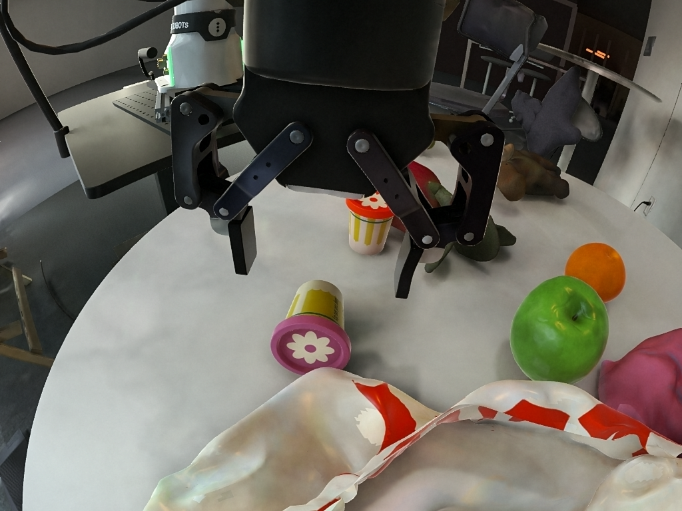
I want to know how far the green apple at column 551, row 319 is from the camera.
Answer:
18.0 cm.
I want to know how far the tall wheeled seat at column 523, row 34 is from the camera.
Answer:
93.0 cm.
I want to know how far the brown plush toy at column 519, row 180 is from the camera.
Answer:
37.2 cm.
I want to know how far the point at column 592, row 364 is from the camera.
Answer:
16.5 cm.
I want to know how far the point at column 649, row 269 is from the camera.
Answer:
35.0 cm.
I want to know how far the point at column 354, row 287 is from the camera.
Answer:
28.7 cm.
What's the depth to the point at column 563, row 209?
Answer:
44.5 cm.
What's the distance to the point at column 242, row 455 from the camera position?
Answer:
13.7 cm.
